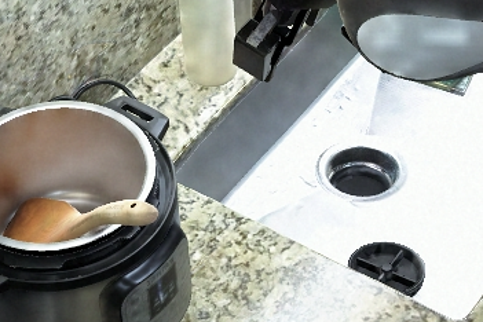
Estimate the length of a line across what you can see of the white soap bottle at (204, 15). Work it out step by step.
Physical span: about 6.3 cm
Endpoints: (180, 17), (233, 14)
Span in the image = sqrt((233 - 180)^2 + (17 - 14)^2) = 53 px
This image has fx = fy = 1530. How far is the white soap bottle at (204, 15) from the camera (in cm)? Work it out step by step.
Depth = focal length * physical span / span in the image = 1530 * 6.3 / 53 = 181.9 cm
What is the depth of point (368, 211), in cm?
190.7
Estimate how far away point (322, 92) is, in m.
2.052
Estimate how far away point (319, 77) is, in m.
2.029
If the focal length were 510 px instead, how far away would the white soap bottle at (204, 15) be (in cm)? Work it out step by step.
Depth = focal length * physical span / span in the image = 510 * 6.3 / 53 = 60.6 cm
